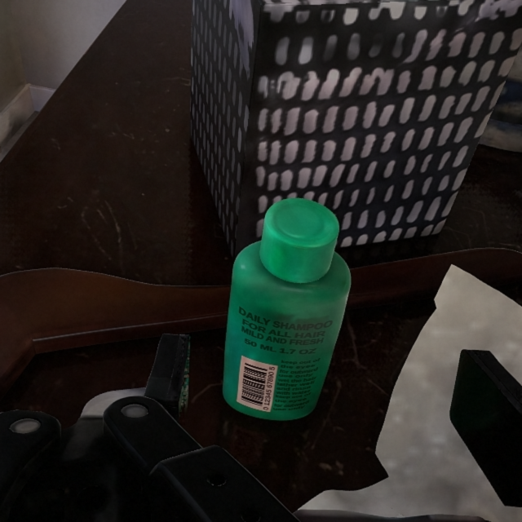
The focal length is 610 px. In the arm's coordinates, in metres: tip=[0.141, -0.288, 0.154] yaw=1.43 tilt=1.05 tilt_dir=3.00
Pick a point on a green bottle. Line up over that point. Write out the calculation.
Green bottle: at (279, 319)
Spot straight below the gripper: (285, 481)
Gap right in the image ≈ -0.009 m
Gap up in the image ≈ 0.024 m
Image right, in the arm's axes = (cos(yaw), sin(yaw)) = (cos(1.43), sin(1.43)) = (0.140, 0.990)
Image up, in the arm's axes = (-sin(yaw), cos(yaw)) = (-0.990, 0.140)
Move = gap right * image right + gap up * image up = -0.009 * (0.140, 0.990) + 0.024 * (-0.990, 0.140) = (-0.025, -0.006) m
New position = tip + move = (0.141, -0.288) + (-0.025, -0.006) = (0.116, -0.294) m
Distance to move = sqrt((-0.025)^2 + (-0.006)^2) = 0.026 m
Lined up before the move (within 0.02 m)? 0.026 >= 0.02, so no
